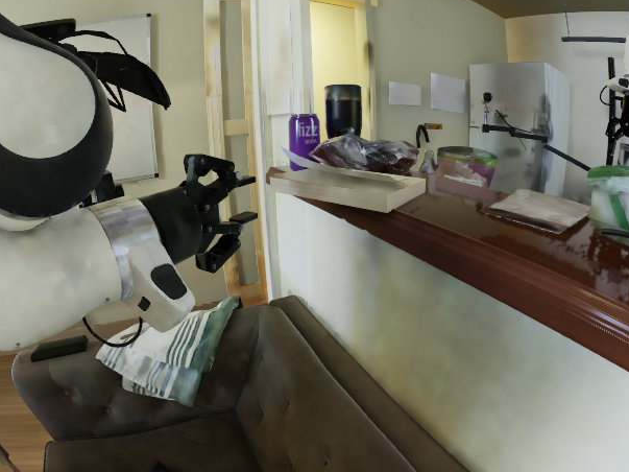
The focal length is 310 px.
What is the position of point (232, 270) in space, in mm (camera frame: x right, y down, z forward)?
(-502, 216, 1870)

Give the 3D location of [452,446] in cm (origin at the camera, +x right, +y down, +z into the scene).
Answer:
(22.8, 34.6, 40.3)

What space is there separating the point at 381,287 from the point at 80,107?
0.496 meters

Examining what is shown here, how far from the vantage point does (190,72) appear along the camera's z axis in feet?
4.637

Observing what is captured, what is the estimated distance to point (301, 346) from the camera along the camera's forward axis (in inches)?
25.02

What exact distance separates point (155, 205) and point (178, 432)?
0.702 meters

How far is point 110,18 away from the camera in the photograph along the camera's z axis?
108.5 centimetres

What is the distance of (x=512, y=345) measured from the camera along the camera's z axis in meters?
0.303

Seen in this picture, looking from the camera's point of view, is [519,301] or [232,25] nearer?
[519,301]

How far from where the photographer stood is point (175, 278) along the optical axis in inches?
9.38

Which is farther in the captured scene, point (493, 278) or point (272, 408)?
point (272, 408)

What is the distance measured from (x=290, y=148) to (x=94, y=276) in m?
0.501

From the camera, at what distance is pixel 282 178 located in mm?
465

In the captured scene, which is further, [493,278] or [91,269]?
[493,278]

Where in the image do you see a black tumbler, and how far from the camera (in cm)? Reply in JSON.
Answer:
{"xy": [344, 98], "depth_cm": 63.5}

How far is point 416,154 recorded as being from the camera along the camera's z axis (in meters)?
0.606

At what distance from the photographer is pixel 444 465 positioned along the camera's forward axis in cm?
37.9

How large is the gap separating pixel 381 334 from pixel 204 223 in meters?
0.381
